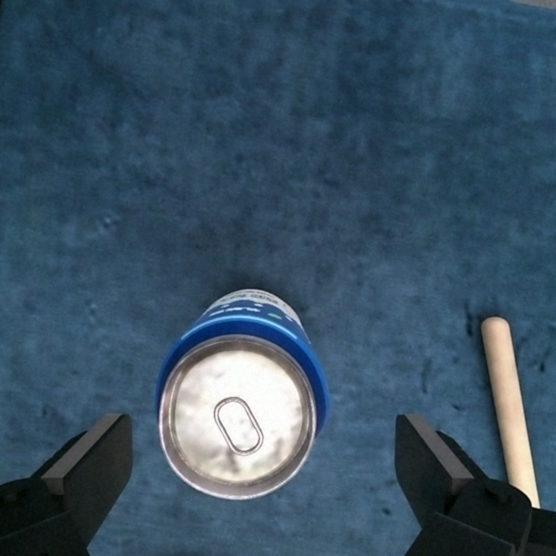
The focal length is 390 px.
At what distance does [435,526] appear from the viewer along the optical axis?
0.214 ft

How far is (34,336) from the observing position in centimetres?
24.3

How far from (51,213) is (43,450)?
0.493ft

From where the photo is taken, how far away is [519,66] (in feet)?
0.763

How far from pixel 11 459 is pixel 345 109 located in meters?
0.301

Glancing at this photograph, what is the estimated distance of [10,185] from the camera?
23.4 centimetres

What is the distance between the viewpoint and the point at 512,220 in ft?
0.788

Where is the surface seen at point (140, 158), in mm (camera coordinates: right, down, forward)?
(-83, -71, 234)

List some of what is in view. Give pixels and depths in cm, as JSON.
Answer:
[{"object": "wooden drumstick", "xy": [507, 381], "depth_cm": 23.4}]

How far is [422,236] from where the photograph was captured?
24.1 cm

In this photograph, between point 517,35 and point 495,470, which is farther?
point 495,470

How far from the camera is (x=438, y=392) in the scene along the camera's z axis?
0.249 m

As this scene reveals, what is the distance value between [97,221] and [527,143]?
0.867 feet

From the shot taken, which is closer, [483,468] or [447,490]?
[447,490]

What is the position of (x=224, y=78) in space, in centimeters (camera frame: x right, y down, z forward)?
(-3.2, -11.8, 23.1)

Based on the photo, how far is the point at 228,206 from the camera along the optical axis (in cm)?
23.8

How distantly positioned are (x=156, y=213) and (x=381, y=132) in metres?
0.144

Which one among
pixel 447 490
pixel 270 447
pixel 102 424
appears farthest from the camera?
pixel 270 447
